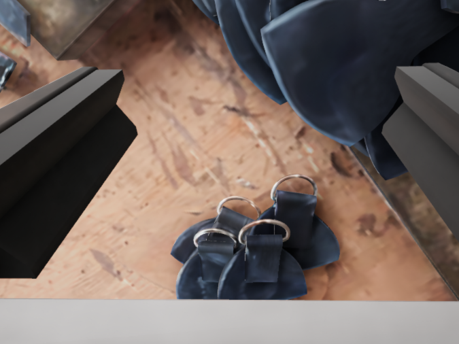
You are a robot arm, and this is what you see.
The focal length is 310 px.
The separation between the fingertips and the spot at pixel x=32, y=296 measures 0.216 m.
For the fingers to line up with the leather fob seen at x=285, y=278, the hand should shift 0.016 m right.
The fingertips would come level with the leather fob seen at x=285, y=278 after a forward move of 0.007 m.
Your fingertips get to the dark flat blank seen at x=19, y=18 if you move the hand 0.099 m left, 0.017 m up and 0.033 m forward.
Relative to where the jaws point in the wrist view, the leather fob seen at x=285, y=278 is 0.114 m down.
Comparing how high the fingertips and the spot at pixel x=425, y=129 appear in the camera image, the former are higher.
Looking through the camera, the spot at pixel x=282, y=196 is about 0.156 m away.
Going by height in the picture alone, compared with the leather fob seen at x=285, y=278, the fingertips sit higher.
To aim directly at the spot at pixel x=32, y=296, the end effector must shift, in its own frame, down.
